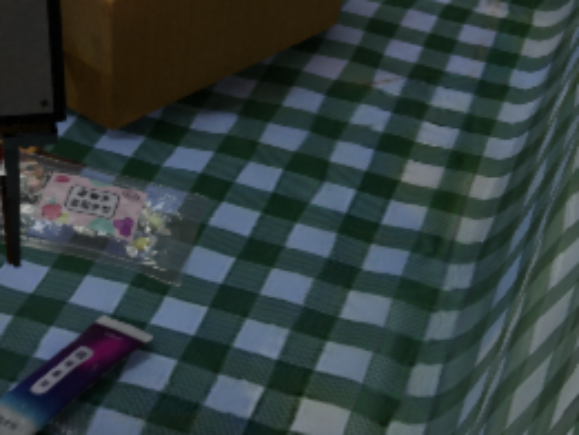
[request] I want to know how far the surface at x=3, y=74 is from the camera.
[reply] 65.1 cm.
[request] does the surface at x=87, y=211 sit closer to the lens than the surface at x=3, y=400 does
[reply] Nope.
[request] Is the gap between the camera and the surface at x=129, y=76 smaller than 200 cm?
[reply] Yep.
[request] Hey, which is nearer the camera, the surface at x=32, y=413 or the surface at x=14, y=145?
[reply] The surface at x=14, y=145.
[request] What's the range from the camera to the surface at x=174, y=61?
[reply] 108.3 cm.
